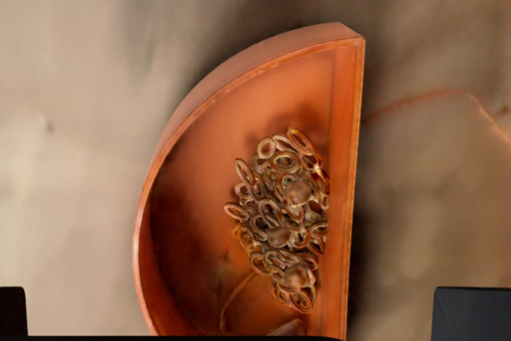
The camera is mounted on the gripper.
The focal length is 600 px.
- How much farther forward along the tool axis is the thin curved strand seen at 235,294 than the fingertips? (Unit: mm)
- About 44 mm.
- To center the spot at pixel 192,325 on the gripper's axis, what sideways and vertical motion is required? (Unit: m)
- The sideways and vertical offset from the gripper's axis to the spot at pixel 192,325 is 0.010 m to the left and 0.023 m down.
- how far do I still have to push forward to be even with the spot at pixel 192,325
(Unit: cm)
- Around 4.7 cm to go.
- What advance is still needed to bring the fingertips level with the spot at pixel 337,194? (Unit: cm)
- Still 2.7 cm.
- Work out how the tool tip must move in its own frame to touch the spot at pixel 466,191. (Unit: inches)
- The fingertips will meet the spot at pixel 466,191 after a gripper-frame move of 2.4 in to the right, 0.6 in up and 1.8 in forward.
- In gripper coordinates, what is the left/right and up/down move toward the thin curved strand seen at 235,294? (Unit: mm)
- You'd move 2 mm to the right and 13 mm down.
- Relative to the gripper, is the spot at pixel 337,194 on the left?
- no
